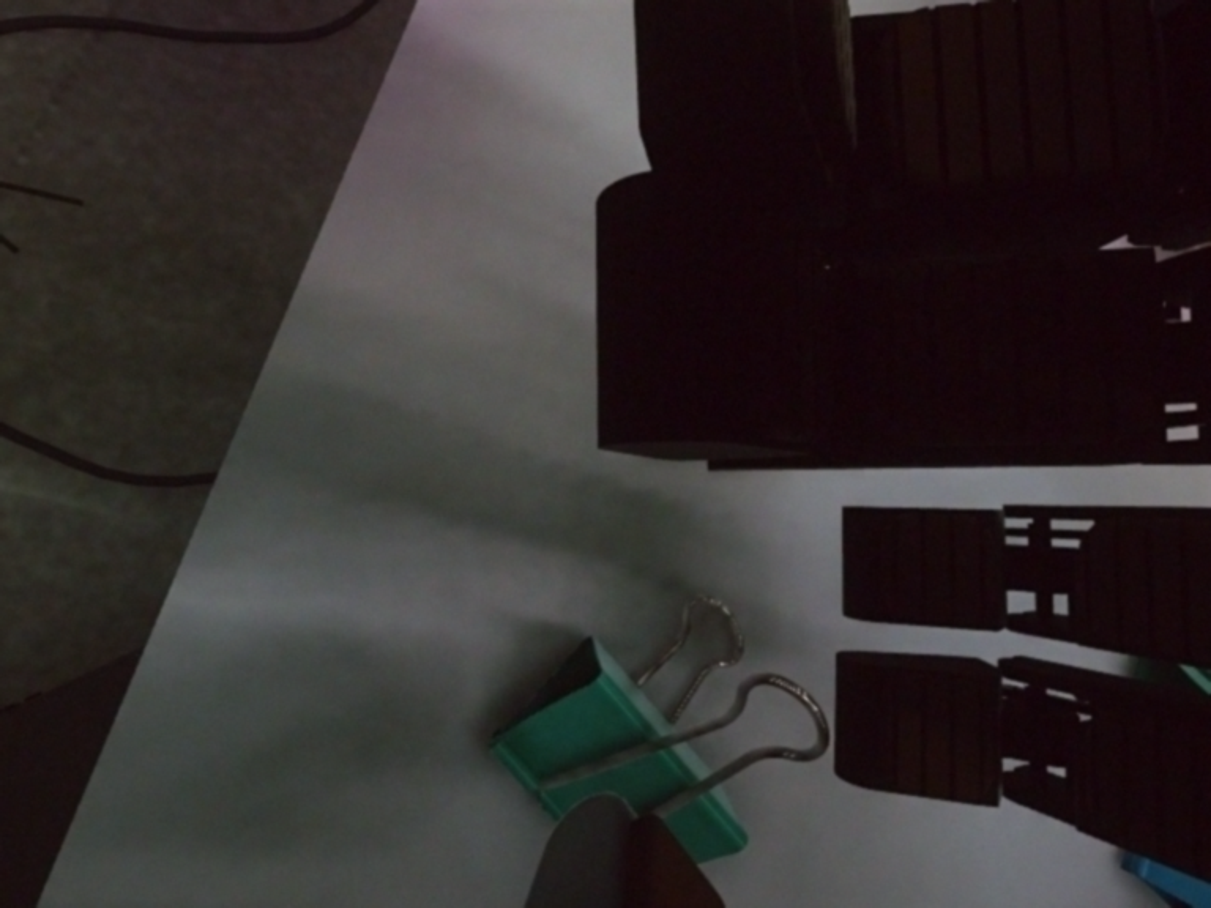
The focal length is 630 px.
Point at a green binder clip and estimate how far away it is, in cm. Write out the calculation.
Pixel: (543, 746)
Edge pixels: (575, 648), (729, 802)
Size in pixels = sqrt((729 - 575)**2 + (802 - 648)**2) = 218 px
Physical size ~ 4.1 cm
Depth = focal length * physical size / size in pixels = 630 * 4.1 / 218 = 11.8 cm
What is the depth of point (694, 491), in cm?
14.6
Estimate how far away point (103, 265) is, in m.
0.651
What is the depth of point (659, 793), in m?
0.112
